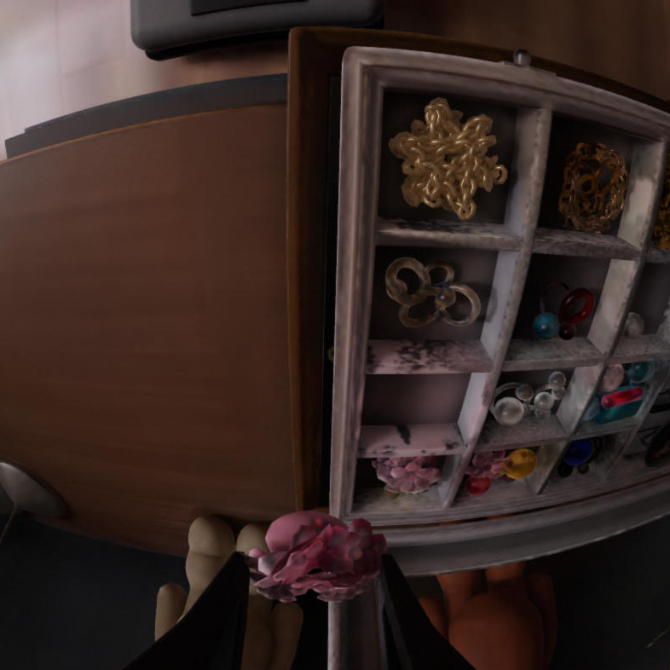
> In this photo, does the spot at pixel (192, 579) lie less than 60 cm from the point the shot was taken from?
yes
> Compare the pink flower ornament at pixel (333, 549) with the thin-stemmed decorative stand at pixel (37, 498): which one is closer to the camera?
the pink flower ornament
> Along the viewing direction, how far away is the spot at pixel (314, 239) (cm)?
12.8 cm
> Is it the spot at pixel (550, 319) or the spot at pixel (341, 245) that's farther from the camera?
the spot at pixel (550, 319)
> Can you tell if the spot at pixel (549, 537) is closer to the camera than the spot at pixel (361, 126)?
no
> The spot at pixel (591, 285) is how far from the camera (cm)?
13.3 cm
